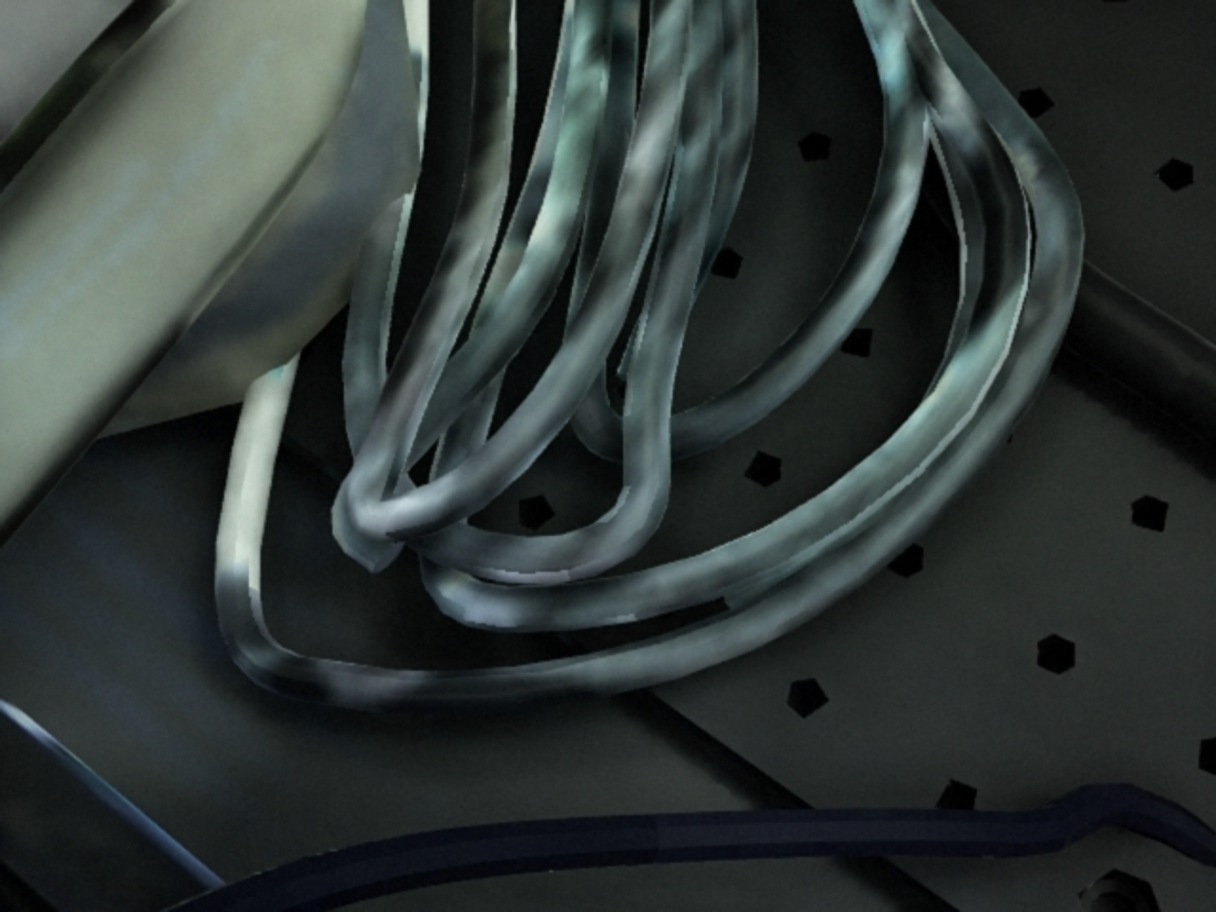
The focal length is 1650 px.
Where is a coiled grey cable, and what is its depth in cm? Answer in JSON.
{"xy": [990, 130], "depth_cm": 23.7}
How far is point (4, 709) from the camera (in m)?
0.256
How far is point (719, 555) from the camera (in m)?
0.227
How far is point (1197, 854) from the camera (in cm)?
22.2
